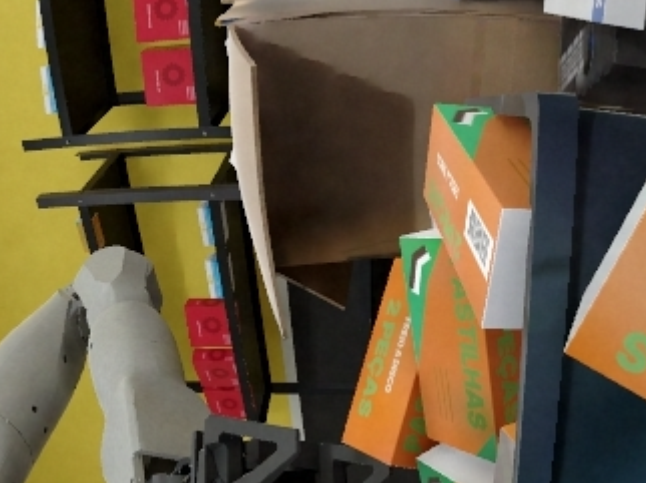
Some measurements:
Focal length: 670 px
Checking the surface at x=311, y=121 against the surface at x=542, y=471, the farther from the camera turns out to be the surface at x=311, y=121.
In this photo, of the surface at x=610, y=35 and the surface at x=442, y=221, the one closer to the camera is the surface at x=442, y=221.
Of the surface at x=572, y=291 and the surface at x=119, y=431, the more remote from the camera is the surface at x=119, y=431.
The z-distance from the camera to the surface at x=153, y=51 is 60.9 in.
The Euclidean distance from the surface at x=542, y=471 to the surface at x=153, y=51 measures 59.9 in.
